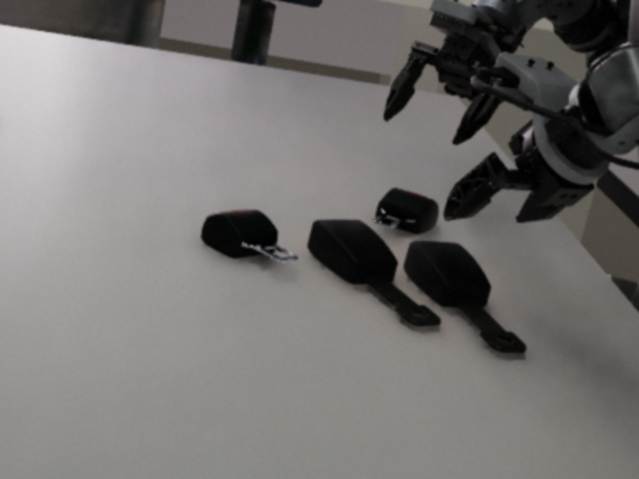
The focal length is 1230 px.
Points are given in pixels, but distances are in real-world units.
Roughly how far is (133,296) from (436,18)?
1.472 ft

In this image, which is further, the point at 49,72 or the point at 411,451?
the point at 49,72

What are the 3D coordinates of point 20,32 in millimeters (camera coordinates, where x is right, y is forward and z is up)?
(-406, 1669, 280)

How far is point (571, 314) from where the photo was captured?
1.049 meters

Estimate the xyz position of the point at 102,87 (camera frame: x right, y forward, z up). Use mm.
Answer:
(-259, 1475, 182)

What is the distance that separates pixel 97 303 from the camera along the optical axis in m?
0.888

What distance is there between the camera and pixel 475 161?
1.477m

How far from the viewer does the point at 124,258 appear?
97.8cm

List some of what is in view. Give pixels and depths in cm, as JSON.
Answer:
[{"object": "black seat belt buckle", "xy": [458, 268], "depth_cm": 101.8}, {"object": "black seat belt extender", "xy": [414, 213], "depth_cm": 116.3}]

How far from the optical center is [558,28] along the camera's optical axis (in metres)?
1.320

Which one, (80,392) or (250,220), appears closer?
(80,392)

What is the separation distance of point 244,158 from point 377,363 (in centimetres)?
47.3

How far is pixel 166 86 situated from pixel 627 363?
30.47 inches

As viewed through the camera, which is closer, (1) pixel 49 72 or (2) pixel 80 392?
(2) pixel 80 392

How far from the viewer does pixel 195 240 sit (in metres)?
1.047

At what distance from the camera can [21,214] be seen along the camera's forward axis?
102.6cm

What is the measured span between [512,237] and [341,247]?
268 millimetres

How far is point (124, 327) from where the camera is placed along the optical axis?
0.859 metres
